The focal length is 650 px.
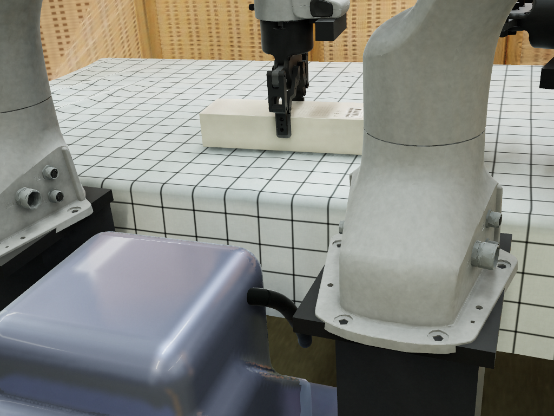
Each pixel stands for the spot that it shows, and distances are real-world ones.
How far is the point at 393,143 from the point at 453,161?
53 millimetres

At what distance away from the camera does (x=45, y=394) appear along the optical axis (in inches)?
22.10

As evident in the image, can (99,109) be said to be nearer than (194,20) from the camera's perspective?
Yes

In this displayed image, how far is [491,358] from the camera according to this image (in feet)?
1.68

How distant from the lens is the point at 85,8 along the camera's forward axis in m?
1.85

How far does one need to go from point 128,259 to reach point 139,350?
0.485 feet

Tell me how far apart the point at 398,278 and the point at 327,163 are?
41.0cm

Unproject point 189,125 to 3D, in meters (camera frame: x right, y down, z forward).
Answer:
(-0.151, -0.141, 1.116)

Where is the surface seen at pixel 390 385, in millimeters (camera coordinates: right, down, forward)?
(115, 179, 655)

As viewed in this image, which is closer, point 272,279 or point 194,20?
point 272,279

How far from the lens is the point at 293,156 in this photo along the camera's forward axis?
3.132ft

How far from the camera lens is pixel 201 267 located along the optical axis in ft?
2.05

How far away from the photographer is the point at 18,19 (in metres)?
0.70

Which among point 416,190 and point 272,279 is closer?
point 416,190

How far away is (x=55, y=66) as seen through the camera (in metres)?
1.91

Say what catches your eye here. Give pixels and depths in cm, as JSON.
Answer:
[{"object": "long white box", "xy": [310, 132], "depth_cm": 93.9}]

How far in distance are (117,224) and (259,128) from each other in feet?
0.82

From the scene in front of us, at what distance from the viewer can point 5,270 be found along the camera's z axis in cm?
69.4
